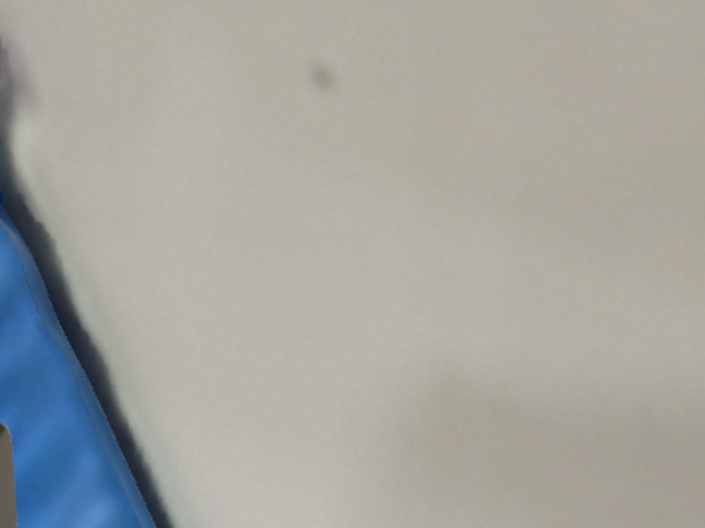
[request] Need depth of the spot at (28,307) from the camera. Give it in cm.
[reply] around 18.3 centimeters
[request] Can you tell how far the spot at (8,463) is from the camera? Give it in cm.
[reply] around 10.7 centimeters
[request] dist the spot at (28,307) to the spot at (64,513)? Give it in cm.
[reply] around 2.5 centimeters
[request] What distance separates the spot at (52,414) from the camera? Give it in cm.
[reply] around 18.2 centimeters
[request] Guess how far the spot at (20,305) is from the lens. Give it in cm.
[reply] around 18.3 centimeters
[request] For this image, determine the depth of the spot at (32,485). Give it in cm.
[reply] around 18.1 centimeters
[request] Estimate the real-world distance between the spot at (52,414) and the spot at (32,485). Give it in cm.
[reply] around 0.9 centimeters
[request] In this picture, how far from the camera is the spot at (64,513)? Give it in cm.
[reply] around 18.0 centimeters
